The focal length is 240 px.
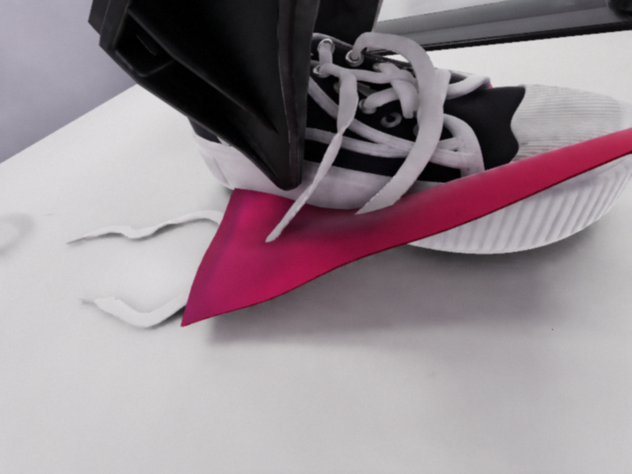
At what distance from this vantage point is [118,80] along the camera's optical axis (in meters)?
0.527

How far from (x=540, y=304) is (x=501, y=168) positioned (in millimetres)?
71

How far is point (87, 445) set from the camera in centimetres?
10.5

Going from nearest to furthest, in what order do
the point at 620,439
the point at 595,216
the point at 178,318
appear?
1. the point at 620,439
2. the point at 595,216
3. the point at 178,318

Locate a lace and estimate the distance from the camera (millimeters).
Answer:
(346, 115), 99 millimeters

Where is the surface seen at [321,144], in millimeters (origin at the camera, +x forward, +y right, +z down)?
(116, 3, -45)

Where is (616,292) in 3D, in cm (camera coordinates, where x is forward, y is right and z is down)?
(9.9, 12.5, 2.3)

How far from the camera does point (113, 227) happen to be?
0.197 metres

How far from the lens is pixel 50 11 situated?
0.424m

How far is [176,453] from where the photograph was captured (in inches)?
3.80

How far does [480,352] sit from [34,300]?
278 millimetres

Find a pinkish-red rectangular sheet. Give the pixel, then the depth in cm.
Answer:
[228, 272], 11.6 cm

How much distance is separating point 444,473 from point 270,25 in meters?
0.152

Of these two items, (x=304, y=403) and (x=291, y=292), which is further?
(x=291, y=292)

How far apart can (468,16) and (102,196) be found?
521 mm

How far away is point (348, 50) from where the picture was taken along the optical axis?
0.412 ft

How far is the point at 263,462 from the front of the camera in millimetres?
89

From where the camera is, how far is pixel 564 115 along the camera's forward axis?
0.326 ft

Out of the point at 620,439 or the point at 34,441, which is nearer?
the point at 620,439
